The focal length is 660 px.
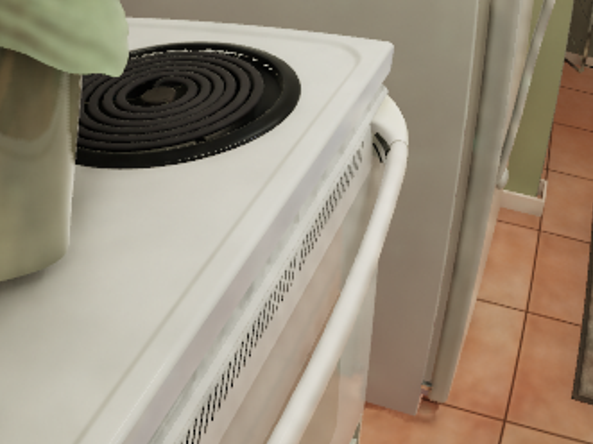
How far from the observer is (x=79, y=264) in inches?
15.86

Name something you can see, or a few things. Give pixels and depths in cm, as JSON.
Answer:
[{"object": "refrigerator door", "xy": [504, 77], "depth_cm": 85.9}]

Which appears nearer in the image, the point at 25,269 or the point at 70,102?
the point at 70,102

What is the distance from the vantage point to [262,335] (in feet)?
1.52

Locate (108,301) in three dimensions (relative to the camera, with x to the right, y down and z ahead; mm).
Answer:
(-110, 46, 375)

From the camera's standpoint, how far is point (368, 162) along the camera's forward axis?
26.21 inches

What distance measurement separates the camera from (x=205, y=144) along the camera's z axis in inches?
19.78

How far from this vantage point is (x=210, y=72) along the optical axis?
602 millimetres

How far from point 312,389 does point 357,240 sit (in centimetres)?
31.7

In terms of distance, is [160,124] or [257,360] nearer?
[257,360]

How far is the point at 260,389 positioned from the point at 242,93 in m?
0.25

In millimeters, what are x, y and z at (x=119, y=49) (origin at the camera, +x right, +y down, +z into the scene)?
(-93, -94, 337)

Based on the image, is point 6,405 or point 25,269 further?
point 25,269

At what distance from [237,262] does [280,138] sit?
0.15m

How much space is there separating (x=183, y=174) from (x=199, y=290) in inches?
5.23

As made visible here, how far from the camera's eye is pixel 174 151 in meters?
0.50

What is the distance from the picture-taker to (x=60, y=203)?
1.232 feet

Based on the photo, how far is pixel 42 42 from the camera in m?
0.28
